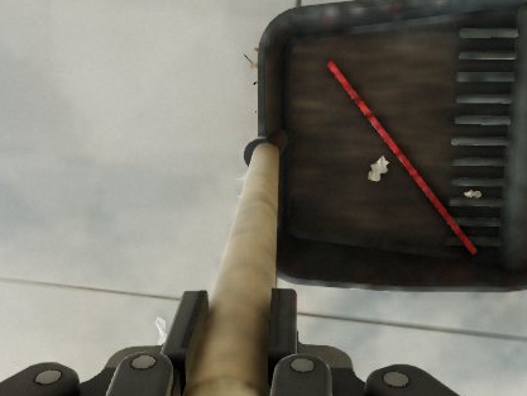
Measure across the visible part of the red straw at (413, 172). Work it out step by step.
Physical size ~ 21.3 cm
Opposite edges: (329, 63), (474, 252)
Size in the image = sqrt((474 - 329)**2 + (252 - 63)**2) = 238 px
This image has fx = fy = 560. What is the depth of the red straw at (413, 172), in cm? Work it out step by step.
Distance = focal length * physical size / size in the image = 560 * 21.3 / 238 = 50.1 cm
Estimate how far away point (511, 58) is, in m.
0.47
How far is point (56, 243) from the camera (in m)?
0.60
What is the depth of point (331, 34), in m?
0.48
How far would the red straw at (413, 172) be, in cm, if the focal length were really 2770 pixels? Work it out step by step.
Distance = focal length * physical size / size in the image = 2770 * 21.3 / 238 = 247.9 cm
